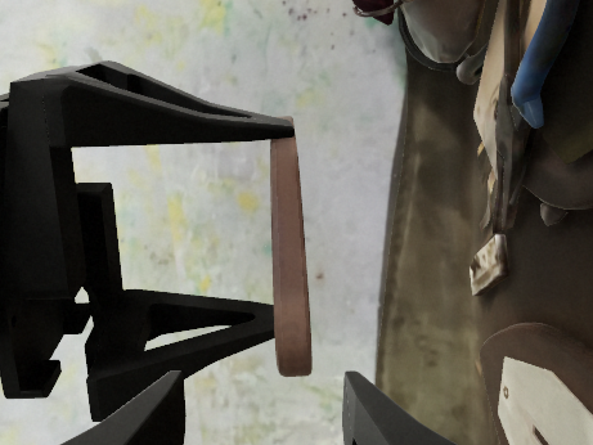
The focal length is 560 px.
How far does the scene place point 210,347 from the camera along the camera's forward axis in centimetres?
20.5

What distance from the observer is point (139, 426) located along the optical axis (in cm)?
8.6

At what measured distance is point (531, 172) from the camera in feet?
1.03

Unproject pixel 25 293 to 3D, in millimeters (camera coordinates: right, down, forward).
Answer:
(-87, 23, 177)

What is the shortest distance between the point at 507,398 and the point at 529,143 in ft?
0.49

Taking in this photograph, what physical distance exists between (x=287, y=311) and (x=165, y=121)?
0.07 meters

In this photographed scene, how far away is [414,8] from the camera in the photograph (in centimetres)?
38.7

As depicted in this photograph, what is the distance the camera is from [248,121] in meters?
0.19

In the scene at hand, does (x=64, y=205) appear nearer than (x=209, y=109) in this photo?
Yes

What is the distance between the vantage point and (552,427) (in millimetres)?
287

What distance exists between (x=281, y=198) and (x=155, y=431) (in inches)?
3.15

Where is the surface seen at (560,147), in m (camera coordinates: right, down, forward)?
(0.125, -0.036, 0.273)

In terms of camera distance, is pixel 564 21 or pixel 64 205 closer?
pixel 64 205

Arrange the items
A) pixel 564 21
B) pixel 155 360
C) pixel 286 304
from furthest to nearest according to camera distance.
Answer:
pixel 564 21
pixel 155 360
pixel 286 304

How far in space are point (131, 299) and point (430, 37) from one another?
28.1cm

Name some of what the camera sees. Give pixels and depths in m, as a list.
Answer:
- small beige block (486, 265): 0.387 m
- white slotted plate (526, 404): 0.316 m

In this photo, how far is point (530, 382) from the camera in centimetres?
31.2

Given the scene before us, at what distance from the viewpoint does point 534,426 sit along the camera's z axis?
30.9 cm
